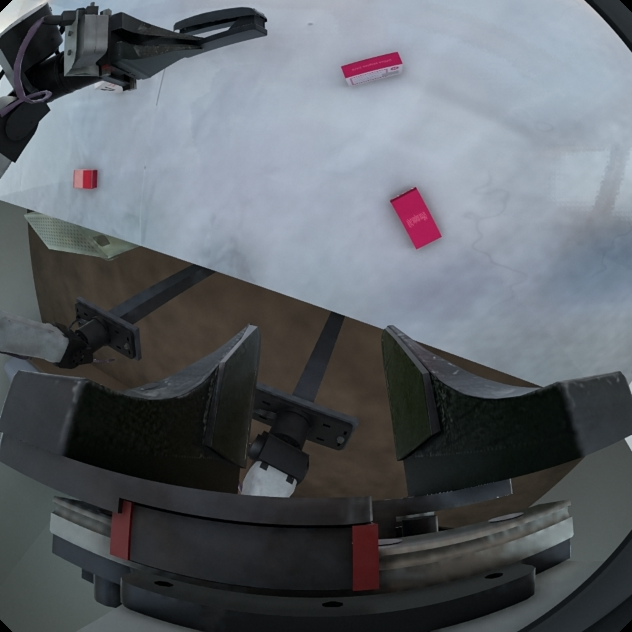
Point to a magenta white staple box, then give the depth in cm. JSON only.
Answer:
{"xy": [382, 69], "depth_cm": 24.6}

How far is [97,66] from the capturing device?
0.17 meters

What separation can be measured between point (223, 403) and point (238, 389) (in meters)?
0.02

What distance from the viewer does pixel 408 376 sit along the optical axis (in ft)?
0.34

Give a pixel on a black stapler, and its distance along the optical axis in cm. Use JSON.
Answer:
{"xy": [252, 24], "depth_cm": 20.6}

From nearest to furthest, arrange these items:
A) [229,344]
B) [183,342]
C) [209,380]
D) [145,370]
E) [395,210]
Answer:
[209,380], [229,344], [395,210], [183,342], [145,370]

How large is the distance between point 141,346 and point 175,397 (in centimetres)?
165.7

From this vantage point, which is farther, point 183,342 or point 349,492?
point 349,492

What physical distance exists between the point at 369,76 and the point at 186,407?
0.37m

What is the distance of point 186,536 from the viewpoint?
25 millimetres

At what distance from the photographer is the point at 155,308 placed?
70.6cm

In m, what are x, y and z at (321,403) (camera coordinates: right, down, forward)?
(0.026, 0.384, 1.291)

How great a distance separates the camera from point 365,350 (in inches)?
44.37

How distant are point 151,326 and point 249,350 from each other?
146.2cm

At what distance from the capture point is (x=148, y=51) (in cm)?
19.3

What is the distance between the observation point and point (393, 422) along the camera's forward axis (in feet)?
0.41

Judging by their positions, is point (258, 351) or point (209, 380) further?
point (258, 351)

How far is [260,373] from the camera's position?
1.30 m

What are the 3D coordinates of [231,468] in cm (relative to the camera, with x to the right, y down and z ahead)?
(-3.3, 5.9, 10.4)
